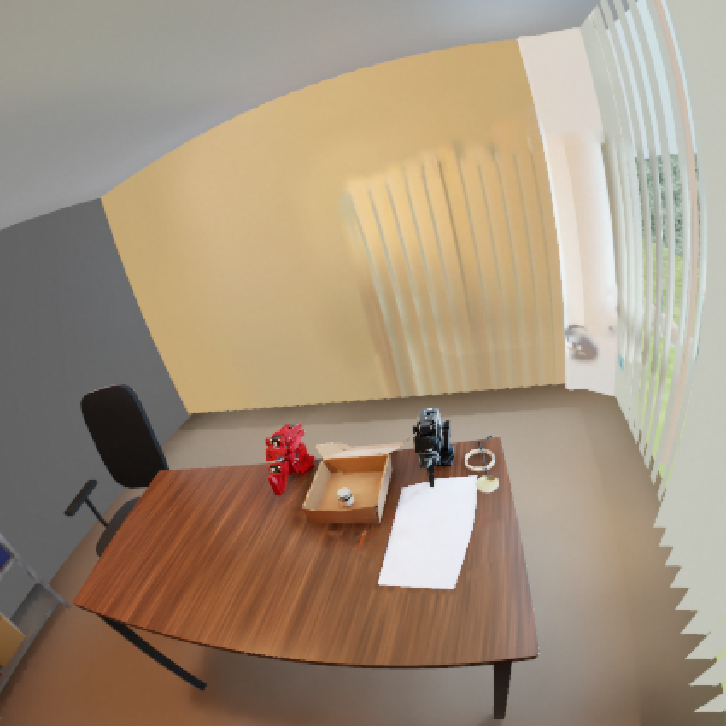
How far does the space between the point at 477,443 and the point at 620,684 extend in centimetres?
108.6

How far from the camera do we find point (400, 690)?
42.81 inches

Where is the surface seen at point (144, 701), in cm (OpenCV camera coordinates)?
(-105.8, 153.9, 112.3)

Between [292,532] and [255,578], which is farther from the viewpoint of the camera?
[292,532]

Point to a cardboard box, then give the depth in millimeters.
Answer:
(349, 462), 1193 millimeters

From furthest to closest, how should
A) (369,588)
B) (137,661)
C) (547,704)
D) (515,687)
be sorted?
(137,661)
(515,687)
(547,704)
(369,588)

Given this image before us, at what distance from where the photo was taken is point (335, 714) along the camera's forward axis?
1039 mm

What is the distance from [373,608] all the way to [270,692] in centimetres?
97.8

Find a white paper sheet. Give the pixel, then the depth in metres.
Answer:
[438, 542], 0.880 metres

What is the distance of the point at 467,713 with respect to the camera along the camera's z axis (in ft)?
3.081

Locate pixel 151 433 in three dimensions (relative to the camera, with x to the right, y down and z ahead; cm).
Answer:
(-100.6, 31.4, 164.3)

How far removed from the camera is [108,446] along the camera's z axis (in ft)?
5.618

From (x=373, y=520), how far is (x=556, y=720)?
1.015 m

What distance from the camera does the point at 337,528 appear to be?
3.316 feet

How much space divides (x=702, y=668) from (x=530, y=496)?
123.2 centimetres

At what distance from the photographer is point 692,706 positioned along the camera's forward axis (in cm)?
59.6

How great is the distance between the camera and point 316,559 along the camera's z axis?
3.038 feet

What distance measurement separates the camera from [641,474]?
1.649 metres

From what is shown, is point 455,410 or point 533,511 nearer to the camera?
point 533,511
